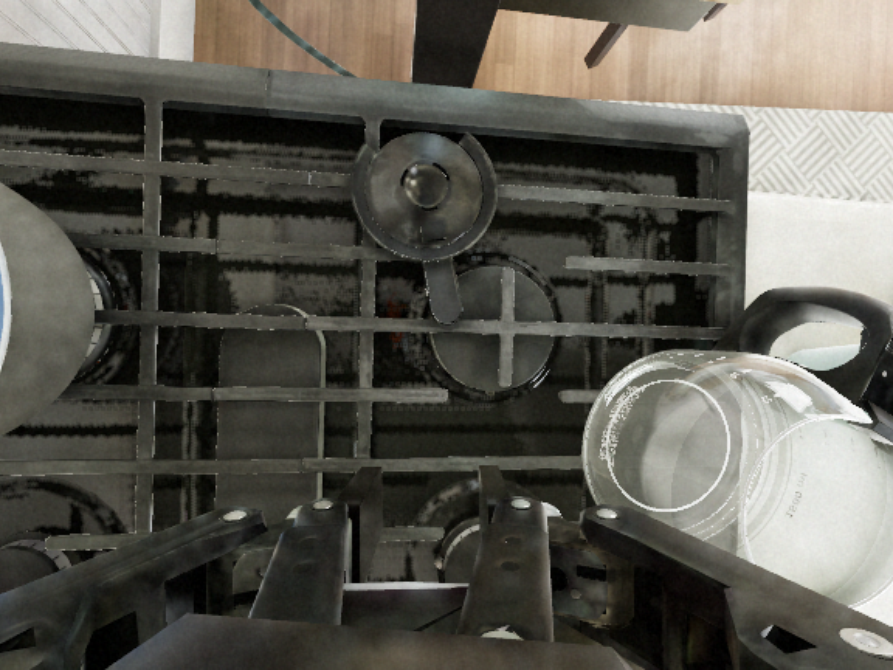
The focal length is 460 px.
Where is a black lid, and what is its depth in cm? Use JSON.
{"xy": [427, 188], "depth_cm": 33.3}
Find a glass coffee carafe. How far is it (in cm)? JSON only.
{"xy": [741, 438], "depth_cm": 23.1}
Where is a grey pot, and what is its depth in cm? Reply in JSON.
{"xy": [55, 279], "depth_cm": 25.2}
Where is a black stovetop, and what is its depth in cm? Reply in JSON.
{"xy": [110, 78], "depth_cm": 30.9}
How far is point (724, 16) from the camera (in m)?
1.392
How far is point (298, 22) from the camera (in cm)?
123.6
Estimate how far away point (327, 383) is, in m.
0.385
